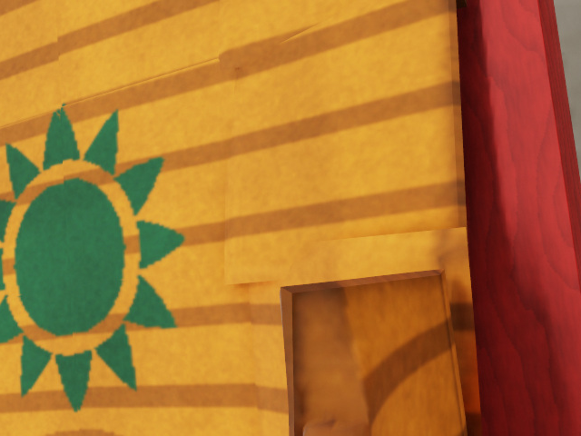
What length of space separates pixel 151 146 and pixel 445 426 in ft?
0.487

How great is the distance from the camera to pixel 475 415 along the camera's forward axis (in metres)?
0.180

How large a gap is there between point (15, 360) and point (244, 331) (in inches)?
4.31

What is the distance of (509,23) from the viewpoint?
8.33 inches

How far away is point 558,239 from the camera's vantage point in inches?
7.97

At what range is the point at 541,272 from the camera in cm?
20.4

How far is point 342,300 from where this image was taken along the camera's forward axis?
13.9 cm

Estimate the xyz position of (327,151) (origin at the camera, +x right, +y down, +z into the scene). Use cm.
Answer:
(1.1, -1.9, 22.6)

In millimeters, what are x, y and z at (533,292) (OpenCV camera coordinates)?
(63, 20, 205)

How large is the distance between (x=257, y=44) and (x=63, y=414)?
15.3 centimetres

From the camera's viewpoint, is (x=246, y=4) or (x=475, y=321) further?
(x=246, y=4)

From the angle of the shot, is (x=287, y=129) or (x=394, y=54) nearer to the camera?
(x=394, y=54)

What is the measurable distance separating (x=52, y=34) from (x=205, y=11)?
0.244 ft

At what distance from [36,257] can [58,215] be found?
20mm

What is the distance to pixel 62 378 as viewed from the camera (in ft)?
0.955

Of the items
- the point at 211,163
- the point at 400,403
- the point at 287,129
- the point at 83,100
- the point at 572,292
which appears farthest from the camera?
the point at 83,100

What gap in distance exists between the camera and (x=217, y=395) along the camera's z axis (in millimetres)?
253

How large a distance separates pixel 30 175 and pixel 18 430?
0.320 feet

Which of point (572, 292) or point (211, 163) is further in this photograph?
point (211, 163)

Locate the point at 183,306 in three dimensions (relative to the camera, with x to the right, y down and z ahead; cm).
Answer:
(-3.5, 2.9, 26.2)

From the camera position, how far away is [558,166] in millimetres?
203

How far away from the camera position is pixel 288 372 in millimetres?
127

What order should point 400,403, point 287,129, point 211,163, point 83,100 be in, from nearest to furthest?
point 400,403 → point 287,129 → point 211,163 → point 83,100
